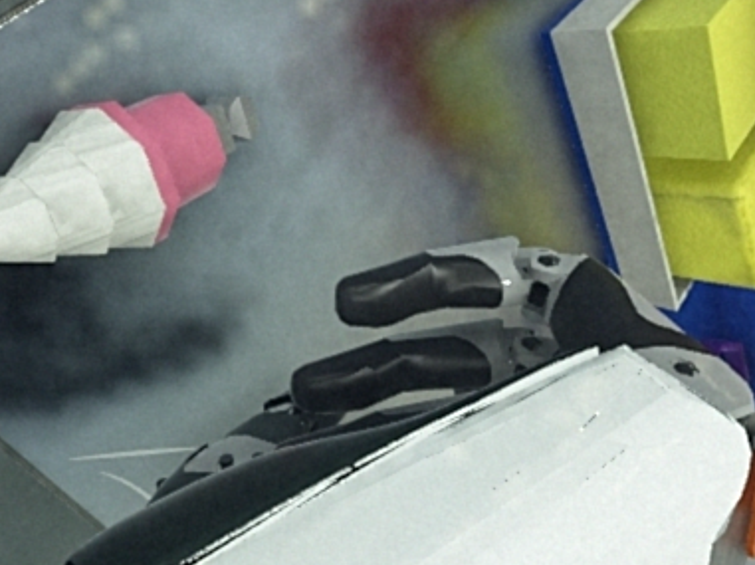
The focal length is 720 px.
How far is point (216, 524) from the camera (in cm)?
7.0
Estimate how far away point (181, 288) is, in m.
0.191
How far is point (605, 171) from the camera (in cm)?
31.9
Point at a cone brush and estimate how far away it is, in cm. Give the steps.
Pixel: (127, 153)
Endpoints: (96, 103), (117, 247)
Apparent size = √((117 − 96)² + (247 − 103)²) = 146 px
Actual size ≈ 3.0 cm
Distance from the camera = focal length × actual size / apparent size = 720 × 3.0 / 146 = 14.8 cm
